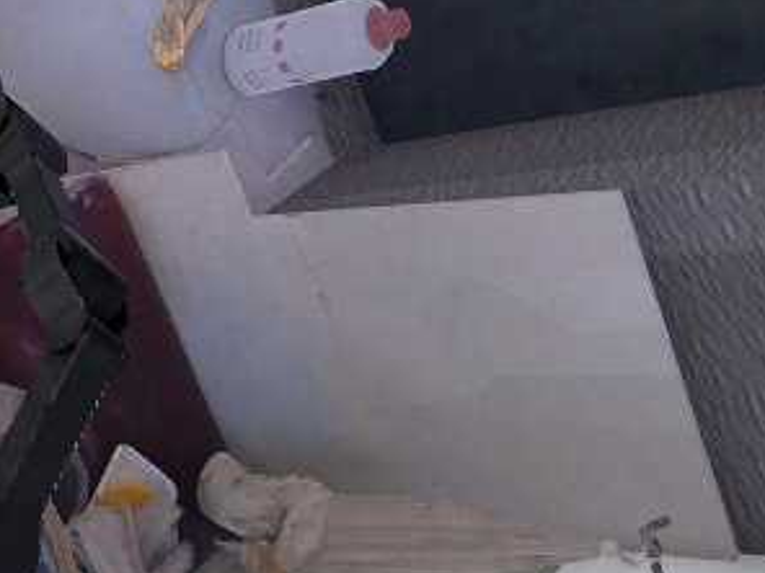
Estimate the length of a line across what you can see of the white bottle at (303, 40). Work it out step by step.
Physical size ≈ 7.5 cm
Endpoints: (297, 12), (314, 82)
Apparent size = √((314 − 297)² + (82 − 12)²) = 72 px
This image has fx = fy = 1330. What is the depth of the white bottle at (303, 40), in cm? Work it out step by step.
Distance from the camera = focal length × physical size ÷ apparent size = 1330 × 7.5 ÷ 72 = 138.5 cm
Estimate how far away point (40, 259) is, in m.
1.036
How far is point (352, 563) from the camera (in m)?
1.266
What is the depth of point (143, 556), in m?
1.457
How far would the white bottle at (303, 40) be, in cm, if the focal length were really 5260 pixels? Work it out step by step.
Distance from the camera = focal length × physical size ÷ apparent size = 5260 × 7.5 ÷ 72 = 547.9 cm
